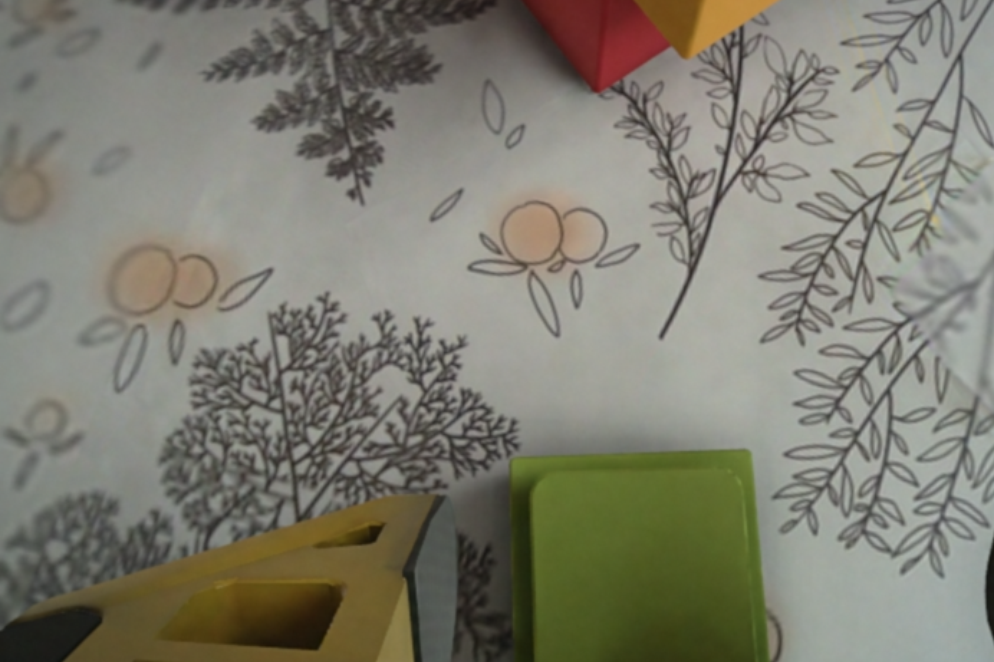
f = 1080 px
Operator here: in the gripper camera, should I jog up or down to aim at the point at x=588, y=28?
Up
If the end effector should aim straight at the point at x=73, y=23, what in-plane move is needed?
9.6 cm to the left; 2.7 cm up
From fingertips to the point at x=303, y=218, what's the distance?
Roughly 9.1 cm
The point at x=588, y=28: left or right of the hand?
Left
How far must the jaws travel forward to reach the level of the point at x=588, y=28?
Roughly 7.4 cm
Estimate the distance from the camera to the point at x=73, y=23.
Roughly 17.8 cm
